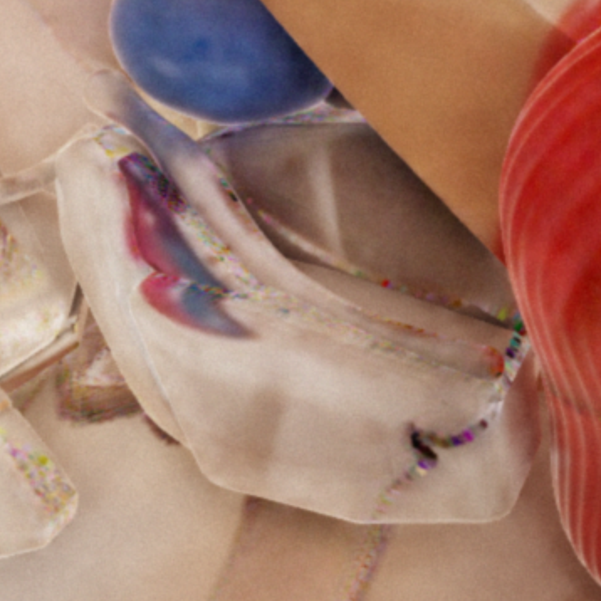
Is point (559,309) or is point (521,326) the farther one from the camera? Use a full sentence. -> In terms of distance to the camera, between point (559,309) and point (521,326) the larger belongs to point (521,326).
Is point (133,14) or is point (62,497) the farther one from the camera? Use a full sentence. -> In terms of distance to the camera, between point (133,14) and point (62,497) the larger belongs to point (133,14).
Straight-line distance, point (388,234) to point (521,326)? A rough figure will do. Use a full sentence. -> A string stretched from point (388,234) to point (521,326) would measure 4cm.
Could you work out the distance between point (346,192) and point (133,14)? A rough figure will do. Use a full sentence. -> Going straight from point (346,192) to point (133,14) covers 8cm.
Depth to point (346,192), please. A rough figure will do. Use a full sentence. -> In camera coordinates, point (346,192) has a depth of 21cm.
